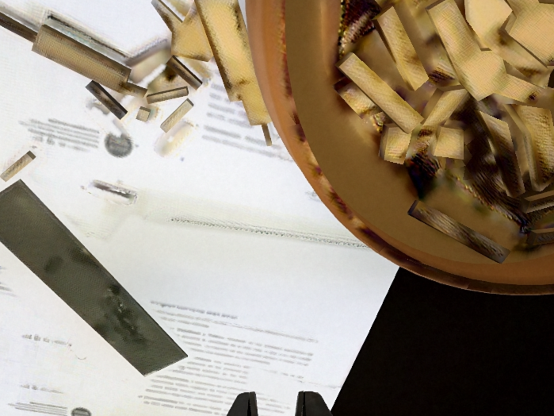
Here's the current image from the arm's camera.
Along the viewing direction, how far away is the round brown bowl at (523,280)?
a: 100 millimetres
b: 48 millimetres
c: 69 millimetres
d: 144 millimetres
d
Please report the distance between the lens and the dark grey rectangular plate at (123,329).
a: 130 millimetres
b: 82 millimetres
c: 206 millimetres
c
Looking at this photo, what's the depth of pixel (369,262)?
a: 48 millimetres
b: 24 millimetres
c: 192 millimetres
d: 96 millimetres
c
is the wooden offcut at (106,72) more distant from the lens than pixel (369,43)
a: Yes
b: No
a
